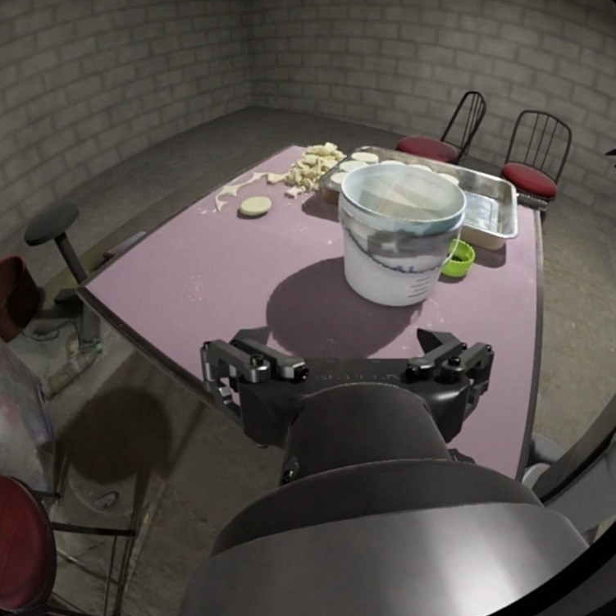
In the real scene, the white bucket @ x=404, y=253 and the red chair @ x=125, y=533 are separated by 1190 millimeters, point to point.
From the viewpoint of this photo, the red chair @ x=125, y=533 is 800 millimeters away.
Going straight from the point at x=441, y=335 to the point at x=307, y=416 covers 121 millimeters.
